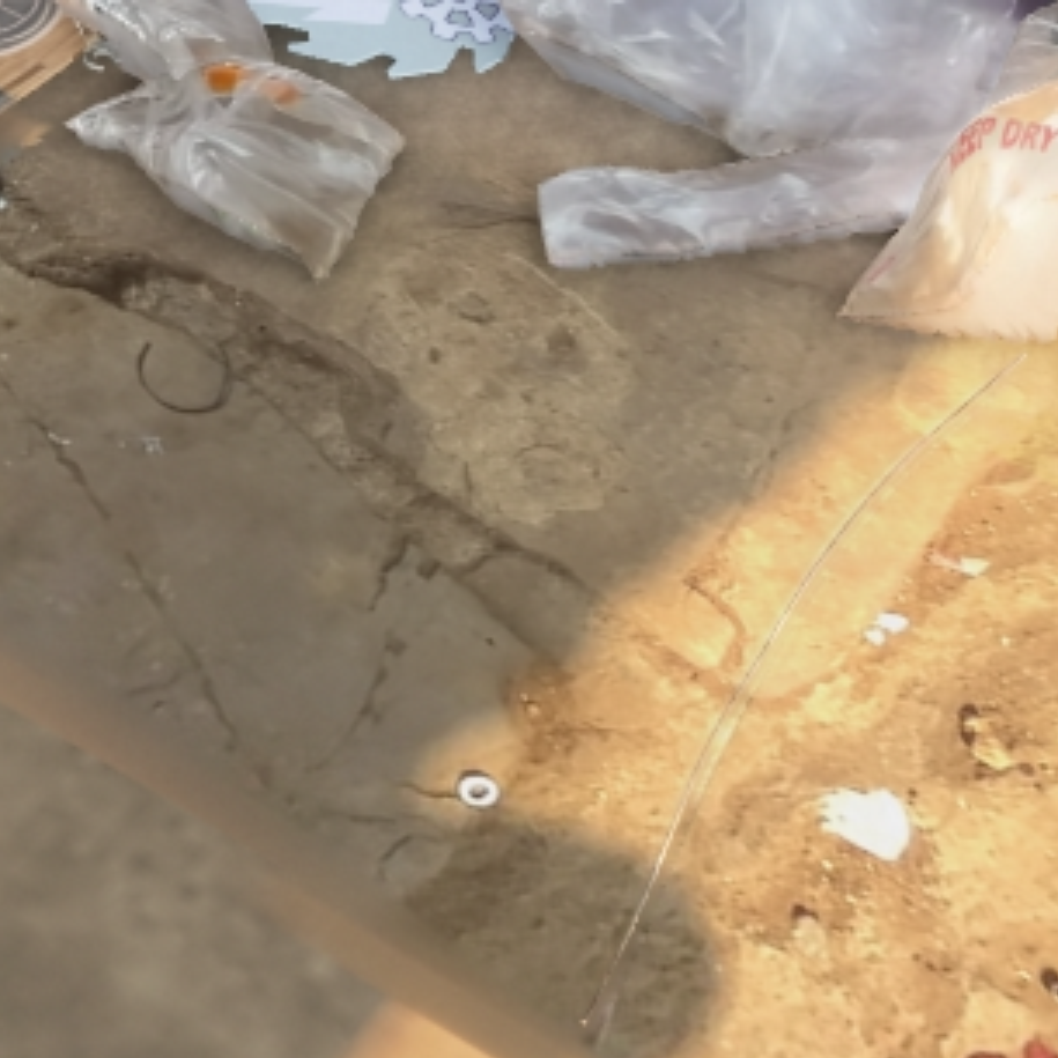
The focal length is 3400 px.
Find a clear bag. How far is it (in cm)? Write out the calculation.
Location: (261, 137)
Opposite edges: (142, 83), (364, 207)
Span in pixels = sqrt((364 - 142)^2 + (207 - 83)^2) = 254 px
True span: about 14.3 cm
Distance = focal length * true span / span in pixels = 3400 * 14.3 / 254 = 191.4 cm
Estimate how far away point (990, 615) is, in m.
1.727
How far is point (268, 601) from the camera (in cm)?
167.8
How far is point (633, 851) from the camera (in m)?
1.619
